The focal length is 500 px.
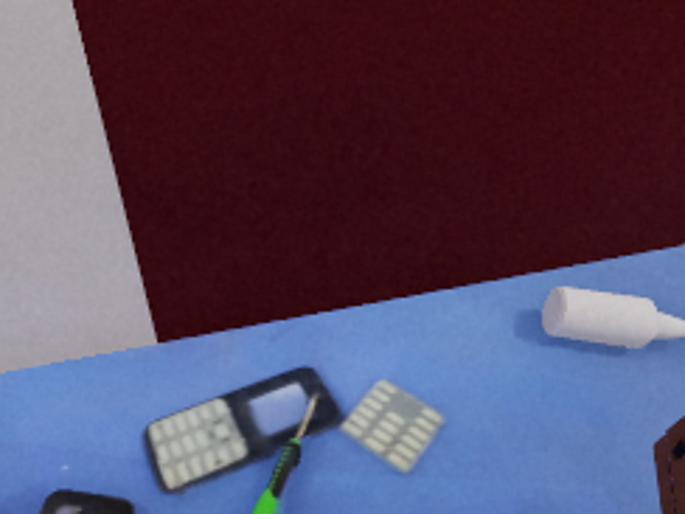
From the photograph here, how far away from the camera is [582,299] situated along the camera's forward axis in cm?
36.0

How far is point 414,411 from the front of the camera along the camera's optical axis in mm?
311

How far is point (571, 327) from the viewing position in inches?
14.09

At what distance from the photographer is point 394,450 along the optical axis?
0.947ft

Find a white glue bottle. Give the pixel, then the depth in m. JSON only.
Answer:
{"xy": [576, 304], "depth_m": 0.357}

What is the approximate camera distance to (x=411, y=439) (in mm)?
296

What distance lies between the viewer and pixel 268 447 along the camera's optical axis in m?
0.274

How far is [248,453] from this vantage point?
0.884ft

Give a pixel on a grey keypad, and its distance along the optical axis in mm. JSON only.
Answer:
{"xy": [408, 422], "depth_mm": 304}

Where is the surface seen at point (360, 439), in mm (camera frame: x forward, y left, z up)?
(291, -6, -110)

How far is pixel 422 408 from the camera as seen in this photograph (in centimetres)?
31.4

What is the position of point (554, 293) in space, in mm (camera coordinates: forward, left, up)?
(374, -136, -30)
